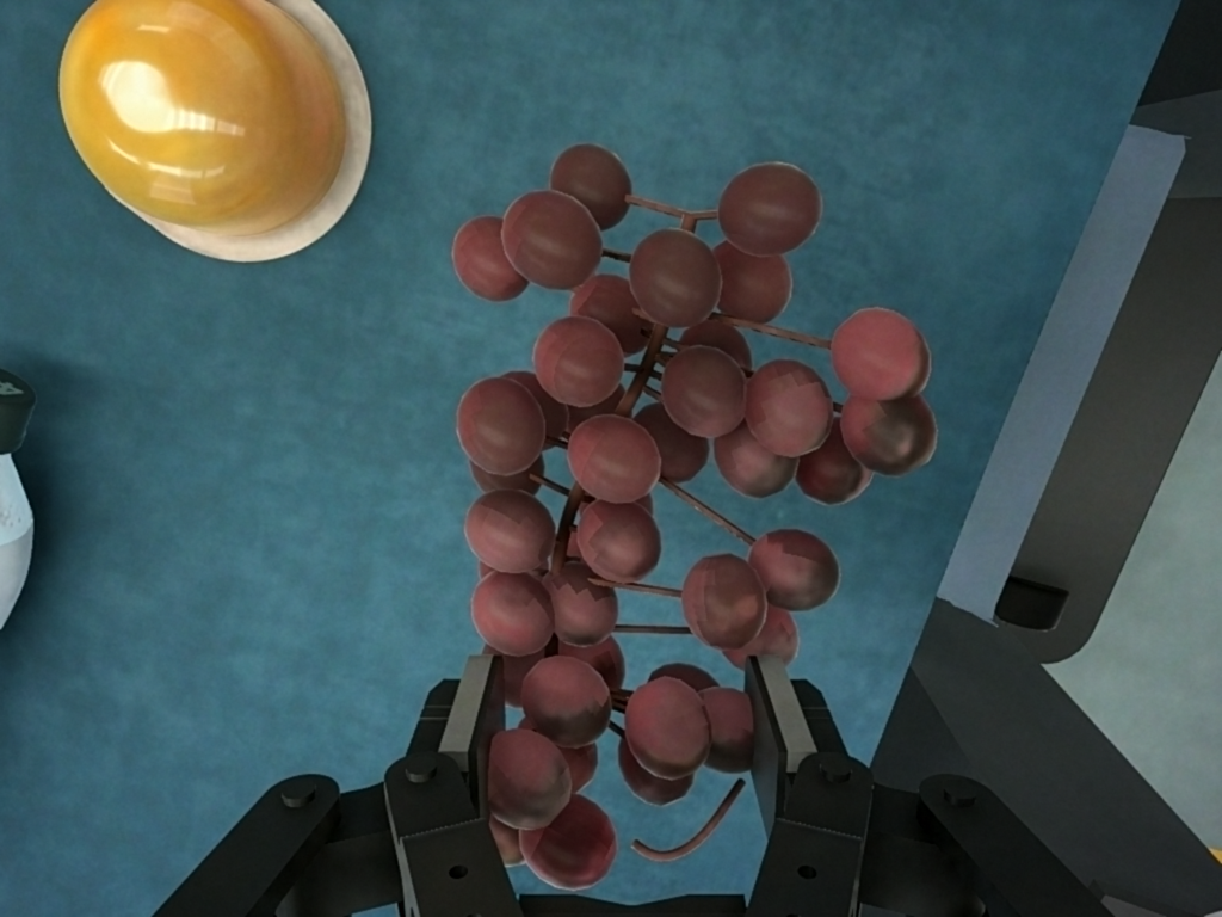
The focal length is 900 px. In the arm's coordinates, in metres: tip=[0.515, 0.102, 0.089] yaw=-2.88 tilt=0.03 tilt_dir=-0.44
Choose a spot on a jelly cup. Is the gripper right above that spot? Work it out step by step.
Jelly cup: pixel (233, 174)
Going straight down, the gripper lands at: (627, 495)
Gap right in the picture ≈ -0.112 m
Gap up in the picture ≈ 0.110 m
Picture right, in the arm's axes = (cos(yaw), sin(yaw)) = (cos(-2.88), sin(-2.88)) = (-0.966, -0.259)
Picture up, in the arm's axes = (-sin(yaw), cos(yaw)) = (0.259, -0.966)
Move = gap right × picture right + gap up × picture up = -0.112 × (-0.966, -0.259) + 0.110 × (0.259, -0.966) = (0.137, -0.077) m
Target = tip + move = (0.515, 0.102) + (0.137, -0.077) = (0.652, 0.025) m
Distance to move = √(0.137² + (-0.077)²) = 0.157 m
Lined up (within 0.02 m)? 0.157 ≥ 0.02, so no
